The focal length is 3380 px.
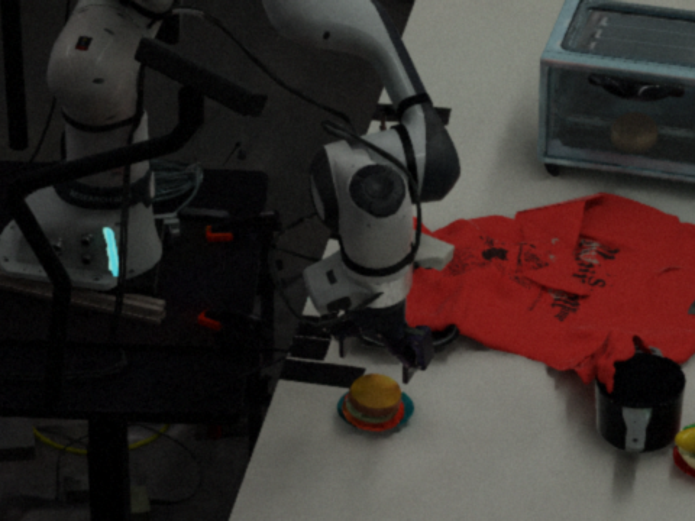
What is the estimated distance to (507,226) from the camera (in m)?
4.721

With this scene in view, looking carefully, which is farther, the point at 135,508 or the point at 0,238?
the point at 135,508

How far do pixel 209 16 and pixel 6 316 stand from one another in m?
0.492

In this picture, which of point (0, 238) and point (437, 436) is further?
point (0, 238)

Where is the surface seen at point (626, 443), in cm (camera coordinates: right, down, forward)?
(34.7, 22.8, 420.3)

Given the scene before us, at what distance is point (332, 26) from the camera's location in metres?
4.116

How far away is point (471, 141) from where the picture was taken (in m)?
4.929

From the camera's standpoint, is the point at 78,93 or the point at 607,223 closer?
the point at 78,93

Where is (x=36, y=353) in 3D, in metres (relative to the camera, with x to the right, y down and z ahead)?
(-0.416, 0.125, 4.525)

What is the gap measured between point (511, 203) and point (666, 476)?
659 mm

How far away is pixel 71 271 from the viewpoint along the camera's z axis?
15.039 feet

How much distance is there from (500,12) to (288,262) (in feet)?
3.236

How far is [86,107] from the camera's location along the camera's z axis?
14.354 feet

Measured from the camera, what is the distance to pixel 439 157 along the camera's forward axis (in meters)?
4.104

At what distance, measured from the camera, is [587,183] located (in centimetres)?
483.4

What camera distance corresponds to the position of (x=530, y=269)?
4624 millimetres

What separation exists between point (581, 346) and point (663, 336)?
111mm
